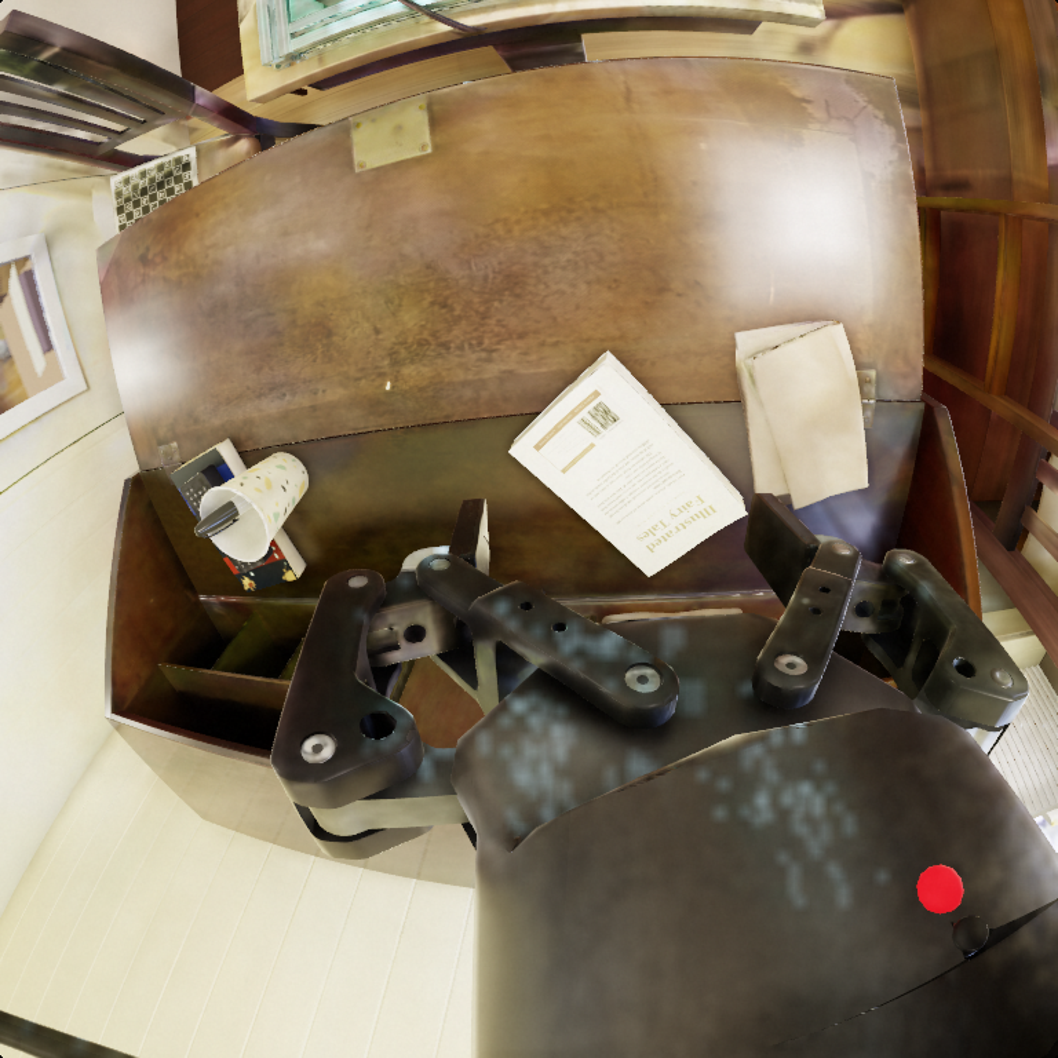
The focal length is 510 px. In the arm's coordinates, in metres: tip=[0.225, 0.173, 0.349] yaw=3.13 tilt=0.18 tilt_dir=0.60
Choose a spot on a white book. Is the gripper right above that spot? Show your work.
White book: pixel (593, 470)
Going straight down, the gripper lands at: (611, 335)
Gap right in the image ≈ -0.013 m
Gap up in the image ≈ -0.120 m
Image right, in the arm's axes = (cos(yaw), sin(yaw)) = (cos(3.13), sin(3.13)) = (-1.000, 0.012)
Image up, in the arm's axes = (-sin(yaw), cos(yaw)) = (-0.012, -1.000)
Move = gap right × image right + gap up × image up = -0.013 × (-1.000, 0.012) + (-0.120) × (-0.012, -1.000) = (0.014, 0.120) m
New position = tip + move = (0.225, 0.173) + (0.014, 0.120) = (0.239, 0.293) m
Length of the move = √(0.014² + 0.120²) = 0.121 m
Lined up (within 0.02 m)? 0.121 ≥ 0.02, so no
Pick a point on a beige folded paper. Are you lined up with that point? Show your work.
Beige folded paper: pixel (809, 418)
Going straight down, the gripper lands at: (611, 335)
Gap right in the image ≈ 0.192 m
Gap up in the image ≈ -0.060 m
Image right, in the arm's axes = (cos(yaw), sin(yaw)) = (cos(3.13), sin(3.13)) = (-1.000, 0.012)
Image up, in the arm's axes = (-sin(yaw), cos(yaw)) = (-0.012, -1.000)
Move = gap right × image right + gap up × image up = 0.192 × (-1.000, 0.012) + (-0.060) × (-0.012, -1.000) = (-0.191, 0.062) m
New position = tip + move = (0.225, 0.173) + (-0.191, 0.062) = (0.034, 0.235) m
Length of the move = √((-0.191)² + 0.062²) = 0.201 m
Lined up (within 0.02 m)? 0.201 ≥ 0.02, so no
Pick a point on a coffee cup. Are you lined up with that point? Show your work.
Coffee cup: pixel (285, 489)
Going straight down, the gripper lands at: (611, 335)
Gap right in the image ≈ -0.324 m
Gap up in the image ≈ -0.136 m
Image right, in the arm's axes = (cos(yaw), sin(yaw)) = (cos(3.13), sin(3.13)) = (-1.000, 0.012)
Image up, in the arm's axes = (-sin(yaw), cos(yaw)) = (-0.012, -1.000)
Move = gap right × image right + gap up × image up = -0.324 × (-1.000, 0.012) + (-0.136) × (-0.012, -1.000) = (0.326, 0.132) m
New position = tip + move = (0.225, 0.173) + (0.326, 0.132) = (0.551, 0.305) m
Length of the move = √(0.326² + 0.132²) = 0.352 m
Lined up (within 0.02 m)? 0.352 ≥ 0.02, so no
